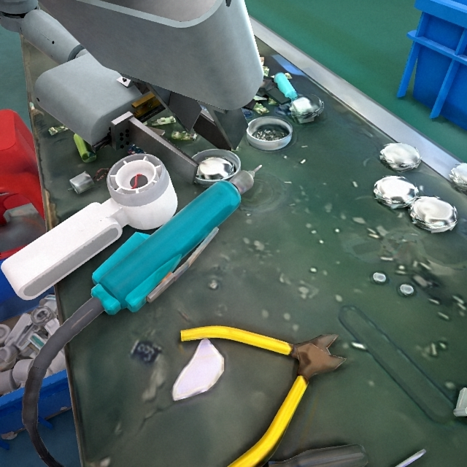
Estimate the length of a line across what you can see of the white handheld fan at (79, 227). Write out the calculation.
Physical span ≈ 16.3 cm
Opposite edges: (3, 271), (169, 176)
Span in pixels = √((169 − 3)² + (271 − 176)²) = 191 px
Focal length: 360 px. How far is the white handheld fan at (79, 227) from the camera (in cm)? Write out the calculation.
Distance from the camera = focal length × physical span / span in pixels = 360 × 16.3 / 191 = 30.7 cm
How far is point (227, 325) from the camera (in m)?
0.292
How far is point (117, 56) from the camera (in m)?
0.269
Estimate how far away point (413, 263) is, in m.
0.327
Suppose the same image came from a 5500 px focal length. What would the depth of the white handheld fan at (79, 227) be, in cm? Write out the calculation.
Distance from the camera = focal length × physical span / span in pixels = 5500 × 16.3 / 191 = 469.4 cm
